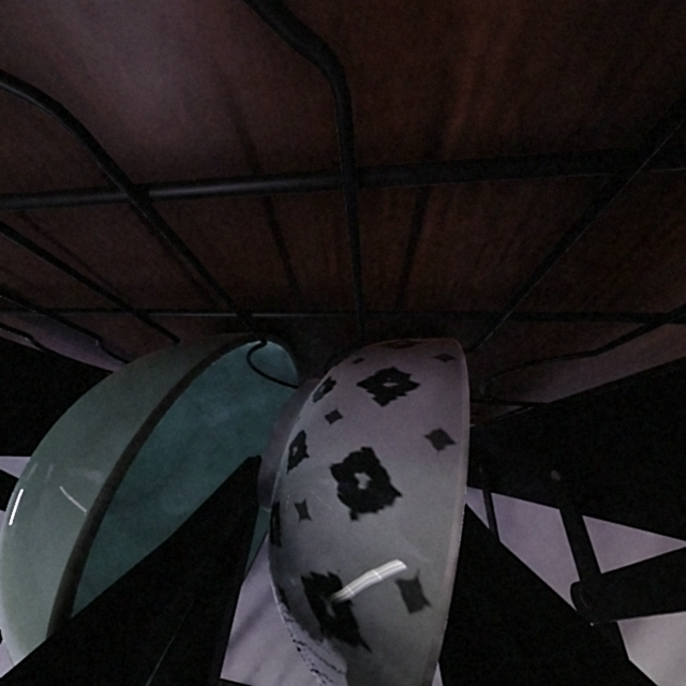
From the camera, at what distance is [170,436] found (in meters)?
0.121

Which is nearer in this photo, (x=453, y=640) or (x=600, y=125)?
(x=600, y=125)

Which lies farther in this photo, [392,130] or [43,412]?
[43,412]

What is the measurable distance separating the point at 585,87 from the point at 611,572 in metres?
0.149

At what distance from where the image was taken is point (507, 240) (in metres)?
0.060

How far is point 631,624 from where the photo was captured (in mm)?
188

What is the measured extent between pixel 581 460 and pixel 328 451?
0.132m

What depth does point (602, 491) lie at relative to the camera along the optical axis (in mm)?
101

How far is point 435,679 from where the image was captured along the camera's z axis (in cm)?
18.7

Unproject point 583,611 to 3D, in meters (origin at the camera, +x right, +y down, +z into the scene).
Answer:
(0.099, 0.110, 0.098)

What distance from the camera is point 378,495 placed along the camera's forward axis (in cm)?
4.5

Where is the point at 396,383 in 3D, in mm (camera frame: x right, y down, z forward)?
(13, 10, 59)

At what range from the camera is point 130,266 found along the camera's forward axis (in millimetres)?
81

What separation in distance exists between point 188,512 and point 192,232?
132mm

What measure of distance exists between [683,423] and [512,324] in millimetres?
57

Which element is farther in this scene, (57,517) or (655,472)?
(655,472)

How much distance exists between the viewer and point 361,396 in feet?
0.195
